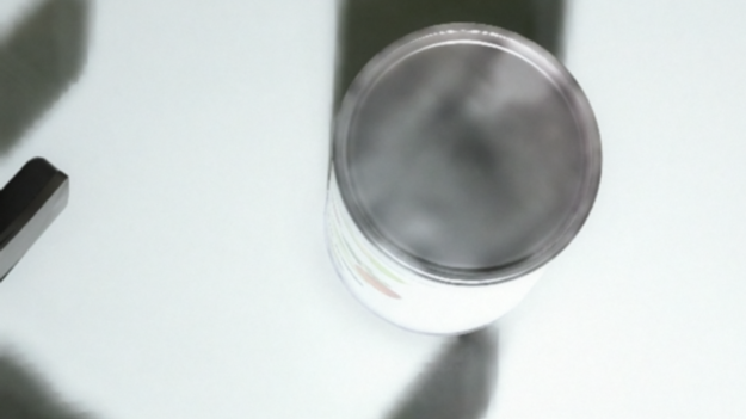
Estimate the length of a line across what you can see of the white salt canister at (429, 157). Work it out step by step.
Real size ≈ 4.1 cm
Endpoints: (348, 89), (552, 260)
Size in the image = sqrt((552 - 348)^2 + (260 - 89)^2) = 266 px
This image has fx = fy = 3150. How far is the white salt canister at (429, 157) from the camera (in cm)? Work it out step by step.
Depth = focal length * real size / size in the image = 3150 * 4.1 / 266 = 48.6 cm
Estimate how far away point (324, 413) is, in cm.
57.1
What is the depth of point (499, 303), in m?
0.531
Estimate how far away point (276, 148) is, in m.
0.575
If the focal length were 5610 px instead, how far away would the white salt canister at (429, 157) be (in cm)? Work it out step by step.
Depth = focal length * real size / size in the image = 5610 * 4.1 / 266 = 86.5 cm
